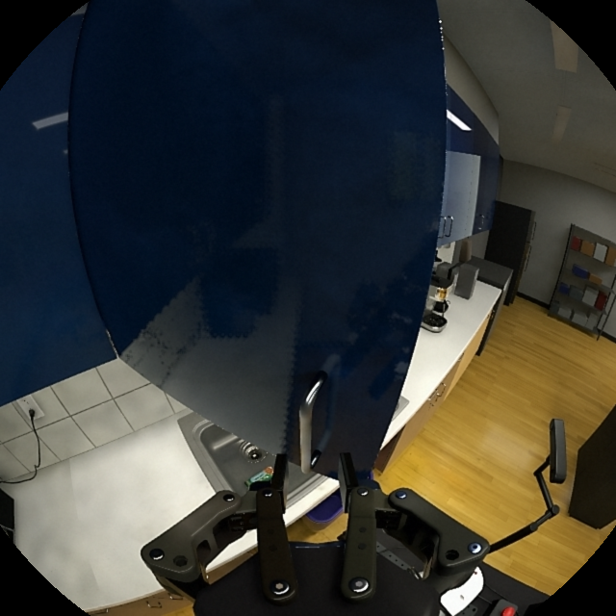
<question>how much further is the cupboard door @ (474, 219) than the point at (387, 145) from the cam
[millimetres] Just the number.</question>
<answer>1390</answer>
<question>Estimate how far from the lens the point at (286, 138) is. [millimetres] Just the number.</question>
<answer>110</answer>
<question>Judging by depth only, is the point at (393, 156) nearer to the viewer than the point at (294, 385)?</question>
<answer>yes</answer>
